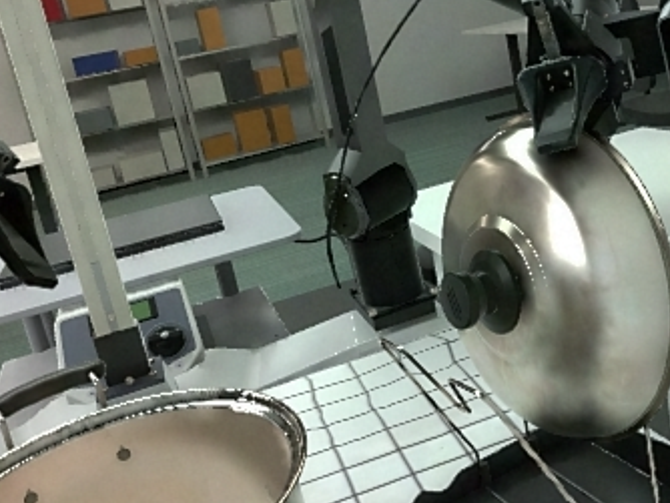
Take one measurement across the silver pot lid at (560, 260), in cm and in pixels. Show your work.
Real size: about 17.5 cm
Edge pixels: (560, 150), (560, 434)
Apparent size = 434 - 150 = 284 px
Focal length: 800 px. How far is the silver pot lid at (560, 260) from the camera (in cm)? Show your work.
Depth = focal length * real size / apparent size = 800 * 17.5 / 284 = 49.3 cm
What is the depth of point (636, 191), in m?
0.445
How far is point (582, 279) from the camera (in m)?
0.442
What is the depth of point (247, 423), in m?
0.526
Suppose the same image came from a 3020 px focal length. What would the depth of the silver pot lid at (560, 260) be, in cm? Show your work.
Depth = focal length * real size / apparent size = 3020 * 17.5 / 284 = 186.1 cm
